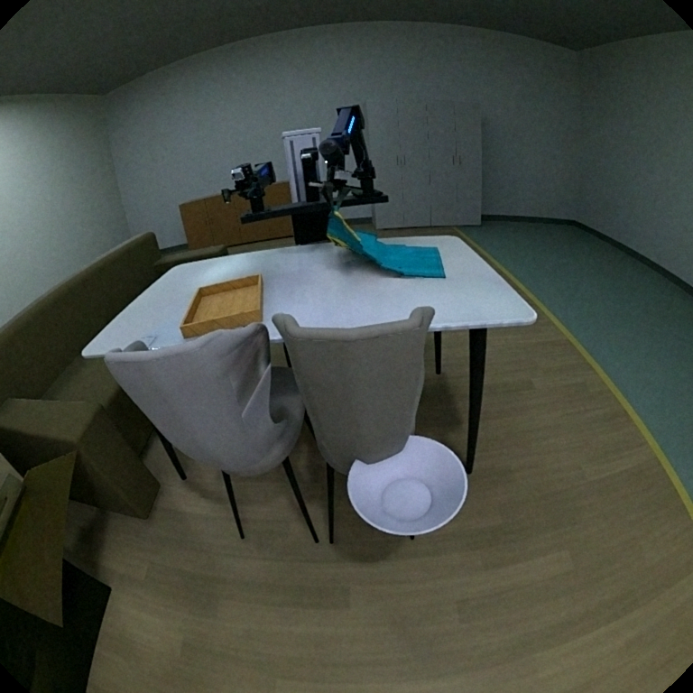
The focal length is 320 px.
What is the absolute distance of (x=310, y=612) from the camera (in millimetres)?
797

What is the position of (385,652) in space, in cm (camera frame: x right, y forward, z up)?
(11.9, 66.1, -92.6)

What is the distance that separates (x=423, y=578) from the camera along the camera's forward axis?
864 mm

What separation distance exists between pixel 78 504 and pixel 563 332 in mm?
3151

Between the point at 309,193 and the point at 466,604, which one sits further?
the point at 309,193

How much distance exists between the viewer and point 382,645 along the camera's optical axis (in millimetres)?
684

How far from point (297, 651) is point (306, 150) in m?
1.793

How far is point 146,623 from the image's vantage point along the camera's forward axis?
69.4cm

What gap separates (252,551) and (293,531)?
0.588 ft

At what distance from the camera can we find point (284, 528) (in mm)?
1075

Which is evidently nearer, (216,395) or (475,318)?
(216,395)

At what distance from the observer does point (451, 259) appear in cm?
111.5

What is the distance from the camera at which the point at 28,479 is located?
54.3 cm

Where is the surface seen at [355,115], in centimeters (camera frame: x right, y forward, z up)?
(3.5, 99.1, 85.7)

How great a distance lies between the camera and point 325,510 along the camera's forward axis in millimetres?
1134

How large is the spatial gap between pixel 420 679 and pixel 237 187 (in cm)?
181.2

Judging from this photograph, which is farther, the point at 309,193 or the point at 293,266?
the point at 309,193
